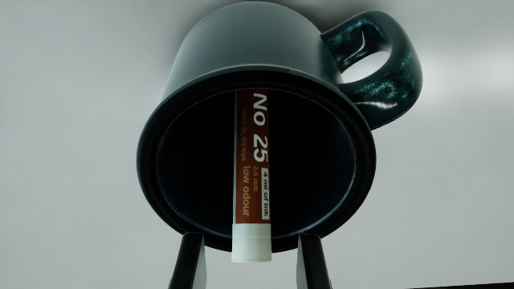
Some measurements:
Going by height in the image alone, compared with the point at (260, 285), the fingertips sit higher.
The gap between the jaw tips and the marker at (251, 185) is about 6 cm.
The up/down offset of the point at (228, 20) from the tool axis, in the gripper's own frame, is 7 cm up.
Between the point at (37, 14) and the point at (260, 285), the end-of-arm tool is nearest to the point at (37, 14).
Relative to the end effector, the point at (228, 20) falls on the left.
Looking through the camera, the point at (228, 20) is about 21 cm away.
